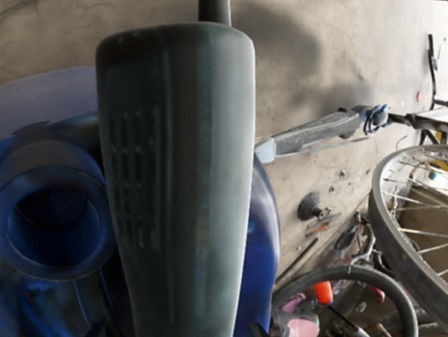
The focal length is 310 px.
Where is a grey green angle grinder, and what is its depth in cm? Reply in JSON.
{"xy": [168, 106], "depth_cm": 8.5}
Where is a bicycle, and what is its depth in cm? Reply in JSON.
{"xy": [407, 270], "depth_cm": 23.2}
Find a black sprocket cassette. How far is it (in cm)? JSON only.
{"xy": [310, 207], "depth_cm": 88.1}
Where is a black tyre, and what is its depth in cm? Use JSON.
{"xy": [292, 287], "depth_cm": 98.2}
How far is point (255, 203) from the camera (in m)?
0.155
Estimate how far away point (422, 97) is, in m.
1.115
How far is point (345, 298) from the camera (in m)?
1.418
